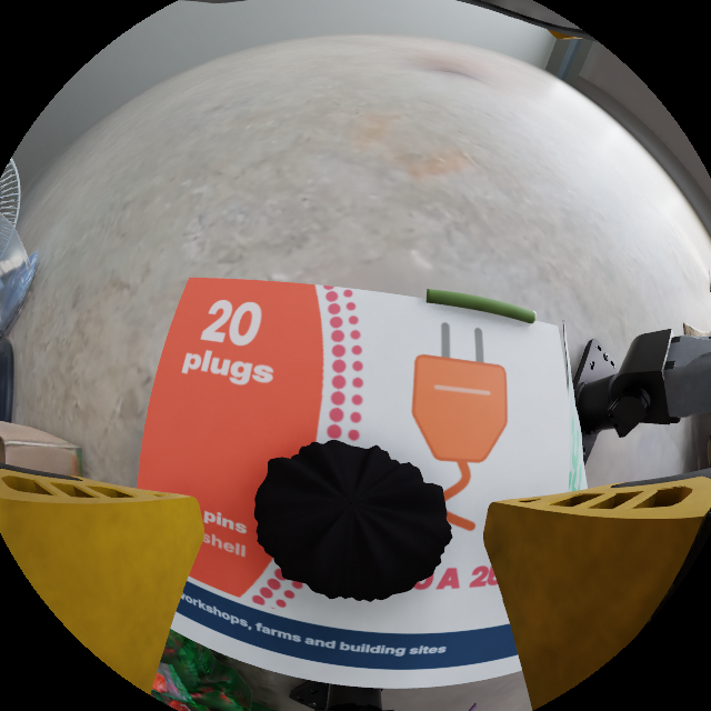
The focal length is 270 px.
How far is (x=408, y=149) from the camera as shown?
40.8 centimetres

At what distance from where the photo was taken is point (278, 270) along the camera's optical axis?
327 mm

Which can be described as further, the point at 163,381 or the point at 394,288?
the point at 394,288

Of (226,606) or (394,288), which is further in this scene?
(394,288)

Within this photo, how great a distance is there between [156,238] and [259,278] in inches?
9.80

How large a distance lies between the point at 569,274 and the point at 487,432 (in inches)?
16.34

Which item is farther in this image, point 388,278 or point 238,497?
point 388,278

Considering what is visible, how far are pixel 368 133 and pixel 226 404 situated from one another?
1.895 ft

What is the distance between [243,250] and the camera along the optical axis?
338 mm

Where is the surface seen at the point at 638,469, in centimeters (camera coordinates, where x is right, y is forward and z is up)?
(45.2, 24.0, -18.2)

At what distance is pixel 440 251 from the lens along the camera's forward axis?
33.5 centimetres

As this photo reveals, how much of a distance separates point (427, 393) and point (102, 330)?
1.604 feet

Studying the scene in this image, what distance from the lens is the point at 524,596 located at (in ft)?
0.114

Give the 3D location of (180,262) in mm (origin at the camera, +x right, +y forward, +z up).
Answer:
(-263, 337, 139)

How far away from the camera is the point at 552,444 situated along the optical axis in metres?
0.083

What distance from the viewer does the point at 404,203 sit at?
361 millimetres

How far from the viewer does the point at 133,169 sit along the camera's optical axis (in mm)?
446
